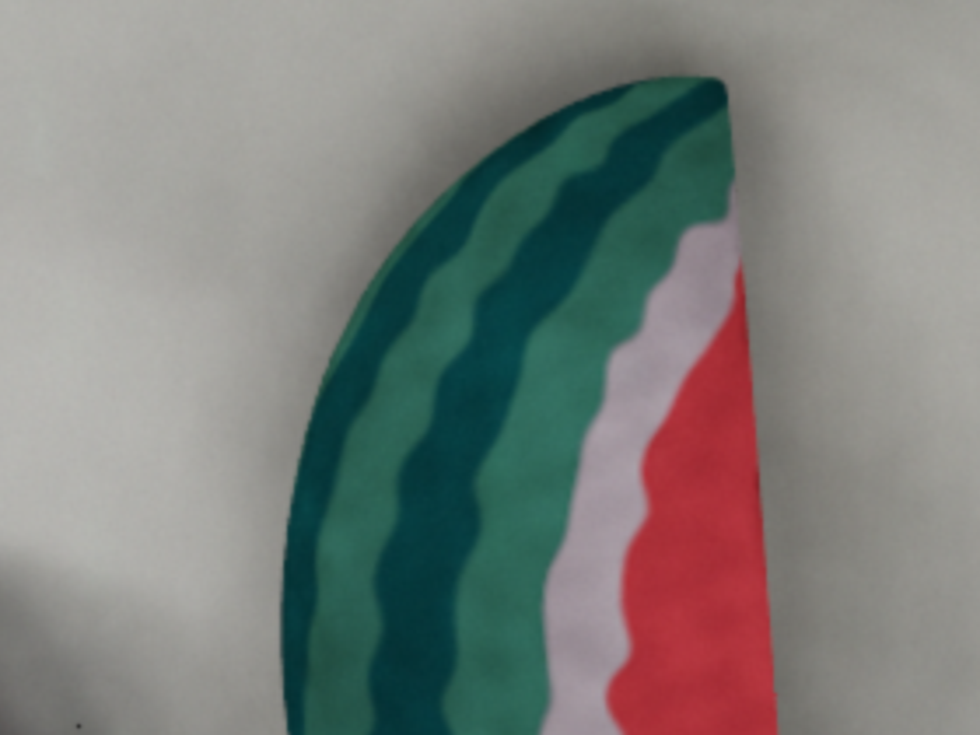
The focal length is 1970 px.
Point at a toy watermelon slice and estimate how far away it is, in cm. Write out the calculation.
Position in the image: (600, 708)
Opposite edges: (280, 593), (766, 558)
Size in the image = √((766 - 280)² + (593 - 558)²) = 487 px
Actual size ≈ 4.8 cm
Distance from the camera = focal length × actual size / size in the image = 1970 × 4.8 / 487 = 19.4 cm
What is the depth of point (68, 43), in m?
0.201
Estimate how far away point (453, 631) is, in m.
0.180
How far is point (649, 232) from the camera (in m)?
0.179
